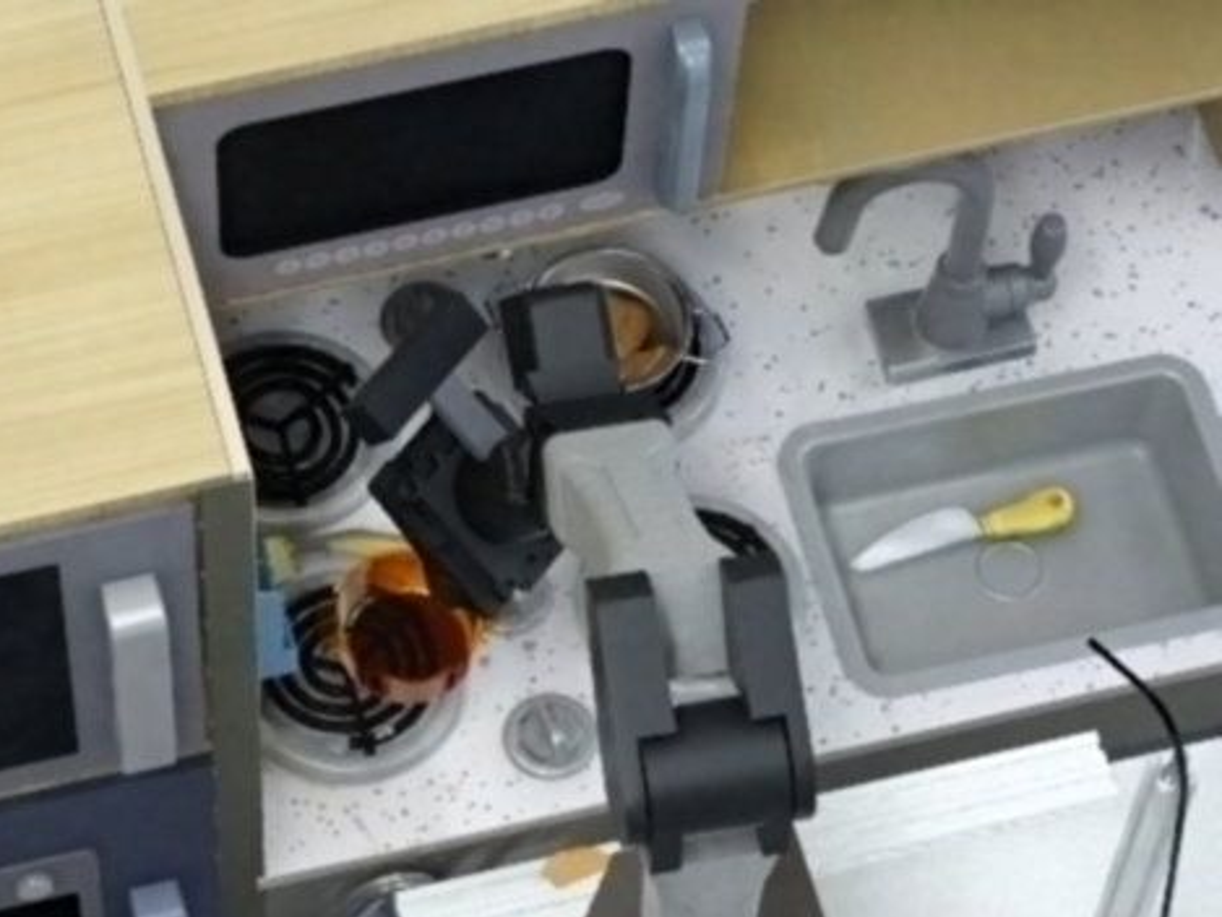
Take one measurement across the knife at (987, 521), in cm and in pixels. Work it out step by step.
True span: about 12.6 cm
Endpoints: (867, 548), (1073, 502)
Span in pixels = sqrt((1073 - 867)^2 + (548 - 502)^2) = 211 px
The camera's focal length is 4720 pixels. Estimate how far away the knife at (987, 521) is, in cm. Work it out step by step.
Depth = focal length * true span / span in pixels = 4720 * 12.6 / 211 = 281.9 cm
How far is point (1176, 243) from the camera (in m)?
2.841
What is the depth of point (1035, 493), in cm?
282.4
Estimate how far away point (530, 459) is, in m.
2.385
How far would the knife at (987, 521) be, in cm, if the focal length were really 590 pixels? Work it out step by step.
Depth = focal length * true span / span in pixels = 590 * 12.6 / 211 = 35.2 cm
